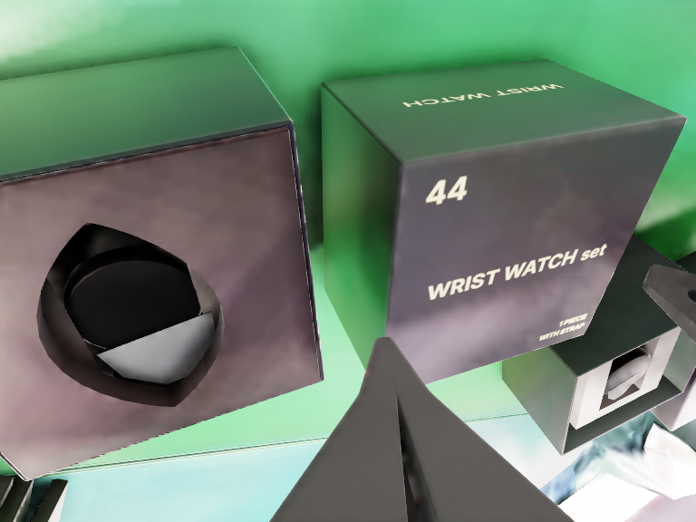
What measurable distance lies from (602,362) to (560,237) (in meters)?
0.112

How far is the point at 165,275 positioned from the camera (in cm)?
12.2

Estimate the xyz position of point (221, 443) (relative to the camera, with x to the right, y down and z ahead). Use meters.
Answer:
(-0.072, 0.104, 0.271)

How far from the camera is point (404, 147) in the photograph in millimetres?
125

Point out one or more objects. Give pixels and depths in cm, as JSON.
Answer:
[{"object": "dark box", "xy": [430, 177], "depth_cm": 12.3}]

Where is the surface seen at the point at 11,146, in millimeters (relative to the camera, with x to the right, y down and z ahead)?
(-70, -24, 98)

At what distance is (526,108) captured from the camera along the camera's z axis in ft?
0.486

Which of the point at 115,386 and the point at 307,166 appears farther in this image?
the point at 307,166

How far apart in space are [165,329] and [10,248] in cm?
4.5

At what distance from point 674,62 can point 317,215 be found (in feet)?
0.598

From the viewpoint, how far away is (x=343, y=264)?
18.4 centimetres

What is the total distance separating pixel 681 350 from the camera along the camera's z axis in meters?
0.291

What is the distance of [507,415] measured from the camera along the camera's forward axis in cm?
38.7

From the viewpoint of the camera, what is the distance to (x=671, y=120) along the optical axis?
14.4cm

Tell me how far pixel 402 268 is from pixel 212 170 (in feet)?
0.206

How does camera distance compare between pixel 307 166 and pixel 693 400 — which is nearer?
pixel 307 166

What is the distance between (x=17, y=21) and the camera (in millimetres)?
127

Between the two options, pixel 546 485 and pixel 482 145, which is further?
pixel 546 485
